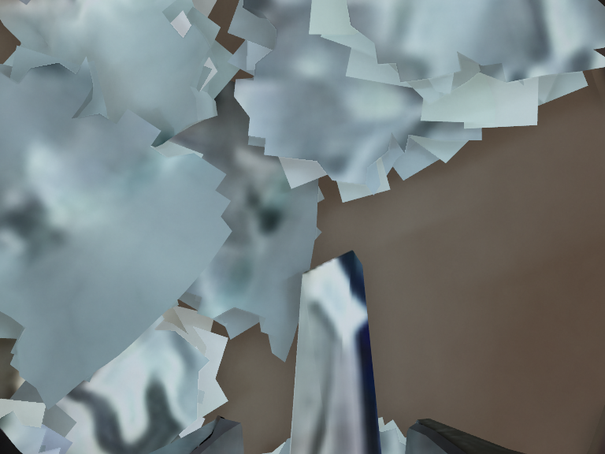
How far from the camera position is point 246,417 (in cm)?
17.9

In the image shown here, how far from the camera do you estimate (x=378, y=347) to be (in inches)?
7.06

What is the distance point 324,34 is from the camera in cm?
13.5

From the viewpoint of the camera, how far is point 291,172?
6.04 inches

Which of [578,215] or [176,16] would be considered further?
[578,215]

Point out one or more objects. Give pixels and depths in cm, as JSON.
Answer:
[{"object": "white tapered block", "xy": [340, 422], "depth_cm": 14.7}]

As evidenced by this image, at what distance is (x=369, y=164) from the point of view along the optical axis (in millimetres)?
150

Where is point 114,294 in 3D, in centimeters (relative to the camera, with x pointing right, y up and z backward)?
(-3.8, -1.4, -13.1)

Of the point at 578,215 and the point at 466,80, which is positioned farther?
the point at 578,215

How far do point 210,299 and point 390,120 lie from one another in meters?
0.059

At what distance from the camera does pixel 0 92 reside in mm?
128

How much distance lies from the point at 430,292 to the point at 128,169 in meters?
0.089

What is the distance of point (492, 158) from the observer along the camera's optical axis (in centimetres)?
17.8

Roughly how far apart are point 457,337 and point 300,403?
0.055 metres

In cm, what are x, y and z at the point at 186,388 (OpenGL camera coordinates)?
(-3.0, -4.1, -16.8)

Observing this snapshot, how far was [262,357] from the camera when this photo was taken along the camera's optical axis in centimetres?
17.9

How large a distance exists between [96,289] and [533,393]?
0.399 feet

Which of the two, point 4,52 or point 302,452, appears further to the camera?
point 4,52
